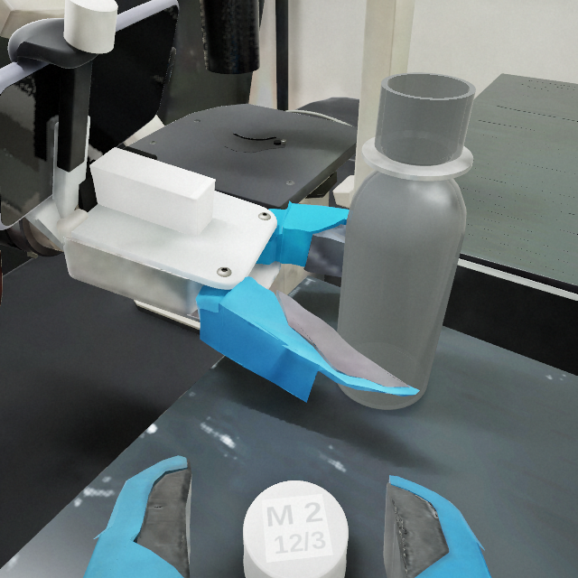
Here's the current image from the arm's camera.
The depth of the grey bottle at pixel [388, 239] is 21.1 cm.
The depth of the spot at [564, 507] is 23.1 cm.
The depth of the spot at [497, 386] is 28.7 cm.
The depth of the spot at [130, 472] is 24.3 cm.
